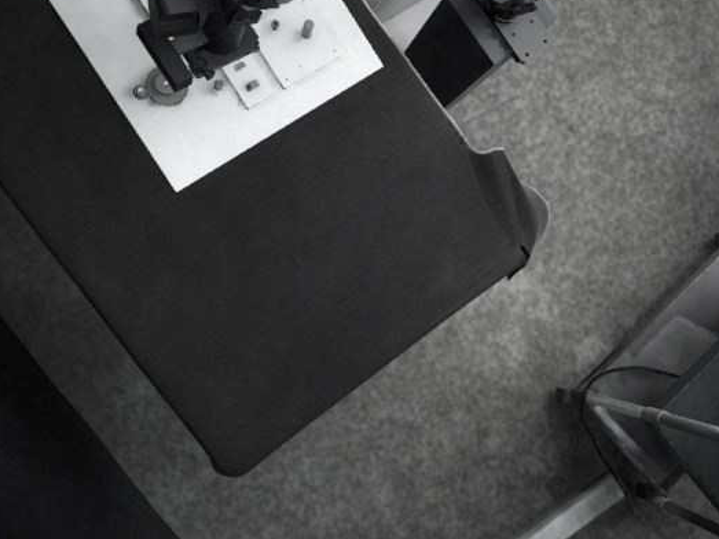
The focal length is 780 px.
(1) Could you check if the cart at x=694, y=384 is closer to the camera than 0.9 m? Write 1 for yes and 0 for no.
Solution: 0
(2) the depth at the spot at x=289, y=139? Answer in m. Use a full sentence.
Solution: The spot at x=289, y=139 has a depth from the camera of 1.23 m.
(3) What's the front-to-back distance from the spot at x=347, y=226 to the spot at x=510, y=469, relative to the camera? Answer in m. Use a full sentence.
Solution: The extra depth of the spot at x=510, y=469 over the spot at x=347, y=226 is 0.85 m.
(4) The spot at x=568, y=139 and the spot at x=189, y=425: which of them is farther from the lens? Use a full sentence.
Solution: Measured from the camera, the farther of the spot at x=568, y=139 and the spot at x=189, y=425 is the spot at x=568, y=139.
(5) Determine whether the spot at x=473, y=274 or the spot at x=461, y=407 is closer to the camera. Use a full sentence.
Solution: In the depth comparison of the spot at x=473, y=274 and the spot at x=461, y=407, the closer one is the spot at x=473, y=274.
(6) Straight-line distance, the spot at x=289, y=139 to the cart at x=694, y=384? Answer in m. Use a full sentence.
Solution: The distance from the spot at x=289, y=139 to the cart at x=694, y=384 is 1.07 m.
